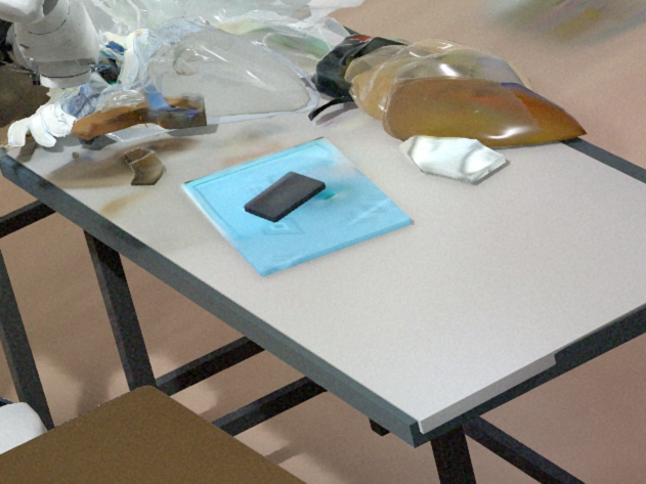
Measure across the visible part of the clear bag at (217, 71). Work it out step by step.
True span ≈ 28.1 cm
Edge pixels: (135, 63), (313, 82)
Span in pixels = √((313 - 135)² + (82 - 63)²) = 179 px
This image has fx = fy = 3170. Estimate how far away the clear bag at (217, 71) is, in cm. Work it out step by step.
Distance from the camera = focal length × true span / span in pixels = 3170 × 28.1 / 179 = 497.6 cm
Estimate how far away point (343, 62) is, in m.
4.74
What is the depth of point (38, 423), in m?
4.93
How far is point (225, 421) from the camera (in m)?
5.14
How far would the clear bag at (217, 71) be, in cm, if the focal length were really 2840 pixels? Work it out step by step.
Distance from the camera = focal length × true span / span in pixels = 2840 × 28.1 / 179 = 445.8 cm
